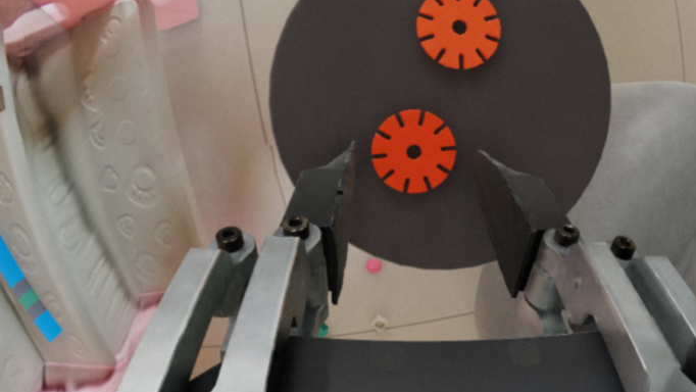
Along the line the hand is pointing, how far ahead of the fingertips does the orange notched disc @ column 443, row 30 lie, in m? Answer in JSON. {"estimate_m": 0.020}
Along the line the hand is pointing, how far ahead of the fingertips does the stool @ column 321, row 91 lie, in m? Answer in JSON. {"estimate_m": 0.014}
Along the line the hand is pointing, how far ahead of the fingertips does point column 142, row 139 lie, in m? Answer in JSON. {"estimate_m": 0.213}
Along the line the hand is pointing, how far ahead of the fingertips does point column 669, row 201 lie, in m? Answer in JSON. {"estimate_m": 0.133}
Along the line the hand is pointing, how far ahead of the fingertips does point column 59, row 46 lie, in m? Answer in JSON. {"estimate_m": 0.194}
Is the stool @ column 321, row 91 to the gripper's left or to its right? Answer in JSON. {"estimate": "left"}
